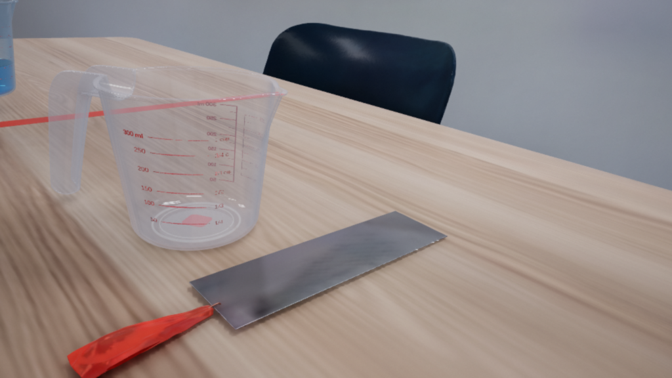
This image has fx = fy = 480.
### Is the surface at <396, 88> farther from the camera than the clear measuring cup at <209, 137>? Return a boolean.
True

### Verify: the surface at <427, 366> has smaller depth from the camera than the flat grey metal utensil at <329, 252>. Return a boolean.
True

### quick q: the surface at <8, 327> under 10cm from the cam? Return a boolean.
False

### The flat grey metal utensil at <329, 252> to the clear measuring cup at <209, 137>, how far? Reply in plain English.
The estimated distance from the clear measuring cup at <209, 137> to the flat grey metal utensil at <329, 252> is 9.1cm.

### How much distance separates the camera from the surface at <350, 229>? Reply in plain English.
The surface at <350, 229> lies at roughly 29.6cm from the camera.

